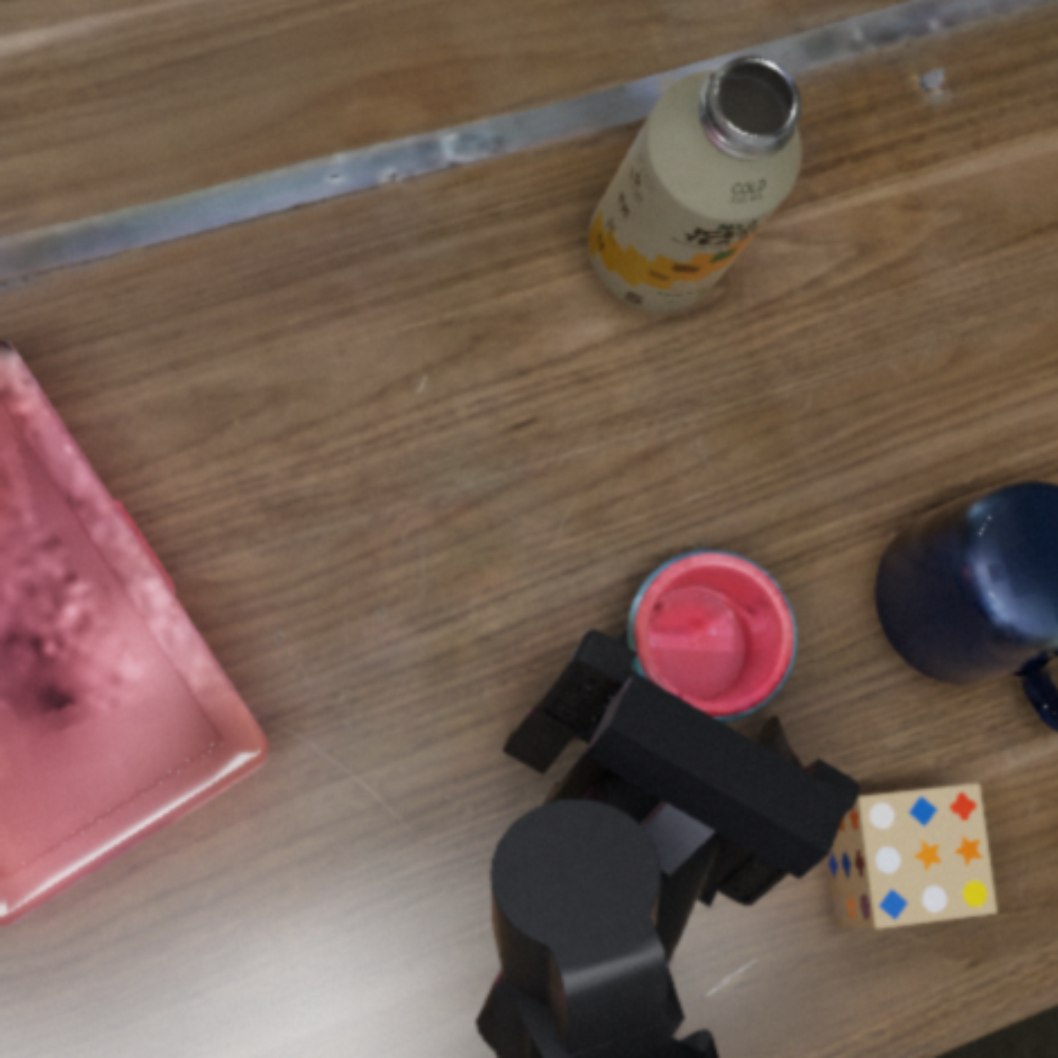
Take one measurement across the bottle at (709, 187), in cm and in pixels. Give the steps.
Actual span ~ 6.5 cm
Edge pixels: (633, 144), (765, 219)
Span in pixels = sqrt((765 - 633)**2 + (219 - 144)**2) = 152 px
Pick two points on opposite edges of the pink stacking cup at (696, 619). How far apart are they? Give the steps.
Actual span ~ 7.0 cm
Edge pixels: (647, 590), (785, 671)
Span in pixels = sqrt((785 - 647)**2 + (671 - 590)**2) = 160 px
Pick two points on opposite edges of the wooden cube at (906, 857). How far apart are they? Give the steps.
Actual span ~ 7.5 cm
Edge pixels: (829, 867), (987, 847)
Span in pixels = sqrt((987 - 829)**2 + (867 - 847)**2) = 159 px
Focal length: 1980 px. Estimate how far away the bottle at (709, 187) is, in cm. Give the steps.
Distance from the camera = focal length * actual span / span in pixels = 1980 * 6.5 / 152 = 84.7 cm
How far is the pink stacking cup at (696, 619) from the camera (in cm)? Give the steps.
Distance from the camera = focal length * actual span / span in pixels = 1980 * 7.0 / 160 = 86.6 cm
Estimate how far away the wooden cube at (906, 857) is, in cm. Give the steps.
Distance from the camera = focal length * actual span / span in pixels = 1980 * 7.5 / 159 = 93.4 cm
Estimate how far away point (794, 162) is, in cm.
80.8
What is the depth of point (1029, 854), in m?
0.926
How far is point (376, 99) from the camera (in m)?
0.917
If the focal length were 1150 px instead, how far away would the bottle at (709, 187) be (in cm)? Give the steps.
Distance from the camera = focal length * actual span / span in pixels = 1150 * 6.5 / 152 = 49.2 cm
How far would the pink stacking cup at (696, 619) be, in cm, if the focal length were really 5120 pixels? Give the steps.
Distance from the camera = focal length * actual span / span in pixels = 5120 * 7.0 / 160 = 224.0 cm
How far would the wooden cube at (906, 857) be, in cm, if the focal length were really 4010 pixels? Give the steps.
Distance from the camera = focal length * actual span / span in pixels = 4010 * 7.5 / 159 = 189.2 cm
